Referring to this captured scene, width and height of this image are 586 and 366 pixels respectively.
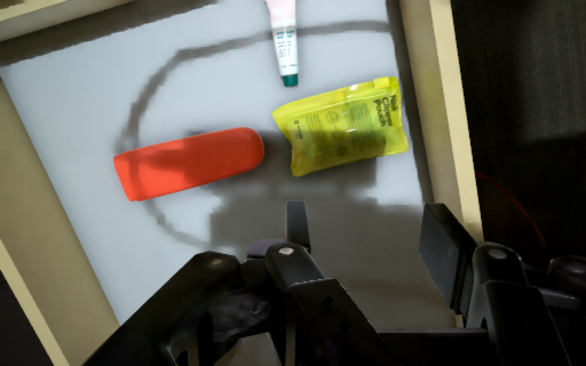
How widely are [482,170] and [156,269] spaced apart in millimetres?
763

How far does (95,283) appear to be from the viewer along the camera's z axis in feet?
1.347

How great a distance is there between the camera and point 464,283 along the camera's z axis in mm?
132

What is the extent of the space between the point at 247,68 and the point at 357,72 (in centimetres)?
8.6

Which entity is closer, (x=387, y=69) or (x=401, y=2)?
(x=401, y=2)

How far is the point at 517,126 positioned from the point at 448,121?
74.0cm

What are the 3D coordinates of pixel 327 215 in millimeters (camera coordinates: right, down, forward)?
(30, 28, 390)

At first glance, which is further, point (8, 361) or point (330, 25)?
point (8, 361)

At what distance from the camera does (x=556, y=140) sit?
0.927m

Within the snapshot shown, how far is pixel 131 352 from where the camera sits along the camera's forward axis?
85 mm

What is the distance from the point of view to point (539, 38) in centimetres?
86.0

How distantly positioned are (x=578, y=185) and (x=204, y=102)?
91.4cm

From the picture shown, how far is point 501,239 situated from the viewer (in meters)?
1.005

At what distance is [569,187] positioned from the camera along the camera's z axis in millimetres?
961

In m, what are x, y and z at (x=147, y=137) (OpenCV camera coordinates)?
(-0.120, -0.037, 0.369)

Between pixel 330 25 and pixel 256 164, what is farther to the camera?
pixel 256 164

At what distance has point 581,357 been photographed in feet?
0.387
